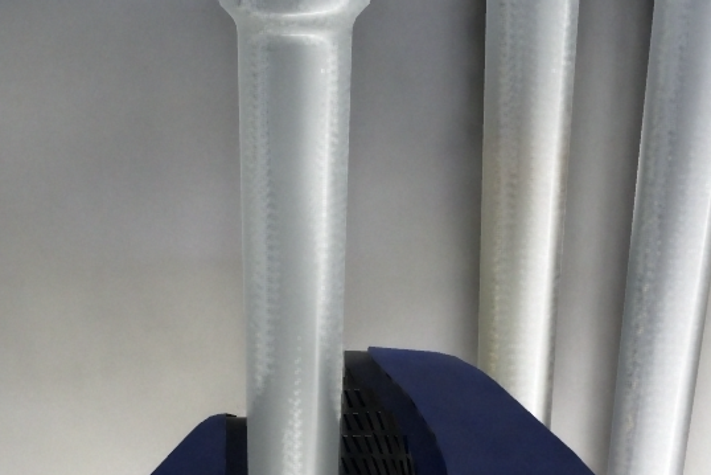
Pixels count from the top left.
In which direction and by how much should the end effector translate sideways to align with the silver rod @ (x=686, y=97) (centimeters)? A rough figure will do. Right: 5 centimeters
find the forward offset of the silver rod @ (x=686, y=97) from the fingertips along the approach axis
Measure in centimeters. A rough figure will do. About 3 centimeters
